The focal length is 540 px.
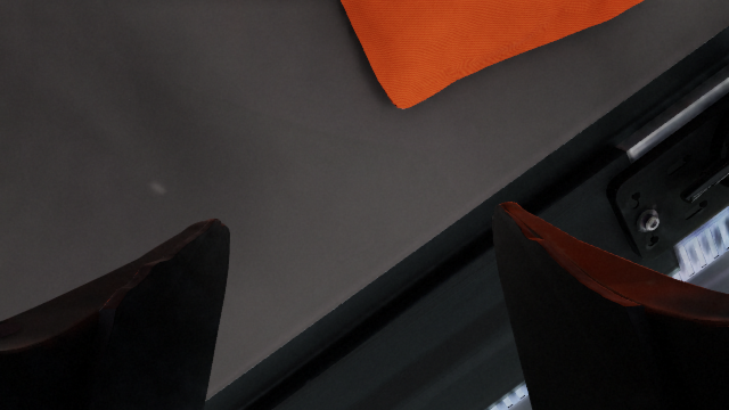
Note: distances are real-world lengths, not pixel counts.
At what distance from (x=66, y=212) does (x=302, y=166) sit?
0.388 ft

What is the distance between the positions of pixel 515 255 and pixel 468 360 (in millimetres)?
257

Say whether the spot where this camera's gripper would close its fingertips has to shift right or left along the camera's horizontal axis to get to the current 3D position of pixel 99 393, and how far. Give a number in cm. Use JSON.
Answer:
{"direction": "left", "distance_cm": 3.7}

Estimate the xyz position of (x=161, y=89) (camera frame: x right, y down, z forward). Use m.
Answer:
(-0.096, -0.055, 0.254)

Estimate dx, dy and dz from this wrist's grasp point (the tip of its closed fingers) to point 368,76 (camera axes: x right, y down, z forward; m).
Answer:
(0.004, -0.069, 0.139)

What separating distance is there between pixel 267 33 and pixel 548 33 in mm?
150

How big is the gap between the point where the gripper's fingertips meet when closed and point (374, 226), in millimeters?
175

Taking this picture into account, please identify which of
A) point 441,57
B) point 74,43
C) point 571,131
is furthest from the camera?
point 571,131

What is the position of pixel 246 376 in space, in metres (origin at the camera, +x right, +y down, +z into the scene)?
(-0.076, 0.110, 0.345)

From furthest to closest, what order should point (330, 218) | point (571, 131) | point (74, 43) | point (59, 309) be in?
point (571, 131) > point (330, 218) > point (74, 43) > point (59, 309)

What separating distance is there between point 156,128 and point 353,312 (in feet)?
0.55

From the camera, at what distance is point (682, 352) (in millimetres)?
66

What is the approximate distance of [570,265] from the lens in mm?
97

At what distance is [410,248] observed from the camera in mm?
328

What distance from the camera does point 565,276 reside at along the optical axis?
0.10 m

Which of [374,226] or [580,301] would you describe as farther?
[374,226]

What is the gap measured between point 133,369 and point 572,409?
3.10 inches

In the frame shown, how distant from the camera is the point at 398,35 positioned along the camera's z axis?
0.26 meters

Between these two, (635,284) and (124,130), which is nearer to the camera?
(635,284)

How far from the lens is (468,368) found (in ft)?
1.21

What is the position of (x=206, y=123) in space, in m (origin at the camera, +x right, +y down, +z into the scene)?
(-0.078, -0.040, 0.266)

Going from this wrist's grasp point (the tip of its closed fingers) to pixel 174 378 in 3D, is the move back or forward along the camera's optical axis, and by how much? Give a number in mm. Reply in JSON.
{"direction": "back", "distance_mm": 31}

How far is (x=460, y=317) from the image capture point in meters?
0.35

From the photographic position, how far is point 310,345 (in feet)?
1.15

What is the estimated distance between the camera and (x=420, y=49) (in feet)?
0.85

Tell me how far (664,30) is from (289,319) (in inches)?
11.09

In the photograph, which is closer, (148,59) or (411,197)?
(148,59)
